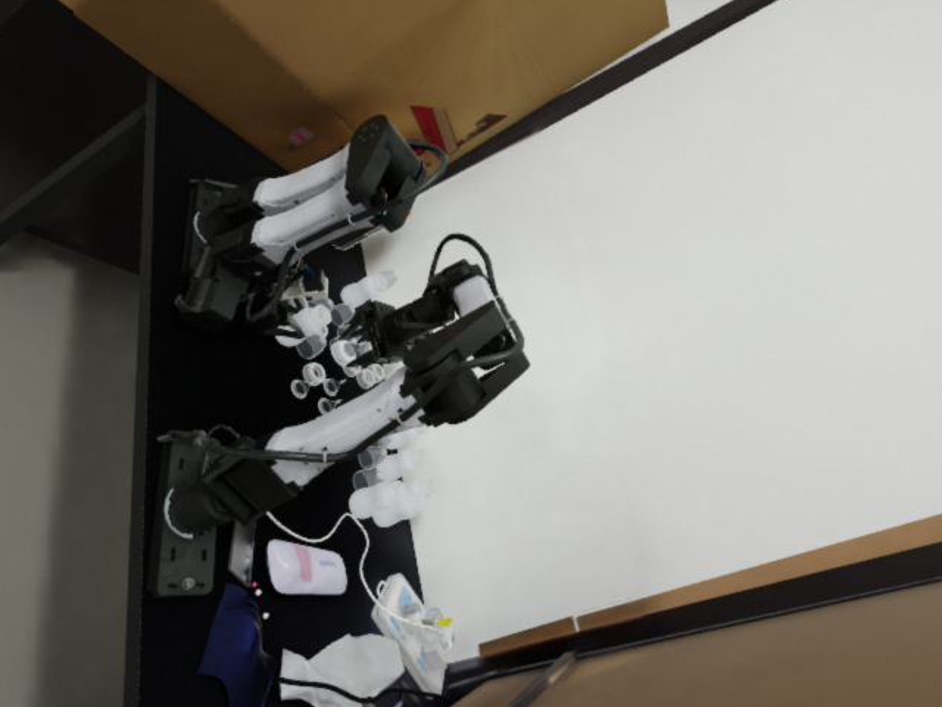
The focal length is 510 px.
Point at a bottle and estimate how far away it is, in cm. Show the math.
Location: (390, 492)
Opposite edges: (350, 509), (404, 487)
Size in the image = sqrt((404 - 350)^2 + (509 - 487)^2) = 58 px
Real size ≈ 10.2 cm
Distance = focal length * real size / size in the image = 510 * 10.2 / 58 = 89.7 cm
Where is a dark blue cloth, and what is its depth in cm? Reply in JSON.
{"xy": [227, 638], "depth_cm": 63.1}
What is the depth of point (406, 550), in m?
1.041
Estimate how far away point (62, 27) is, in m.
1.489
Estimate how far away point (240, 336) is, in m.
0.860
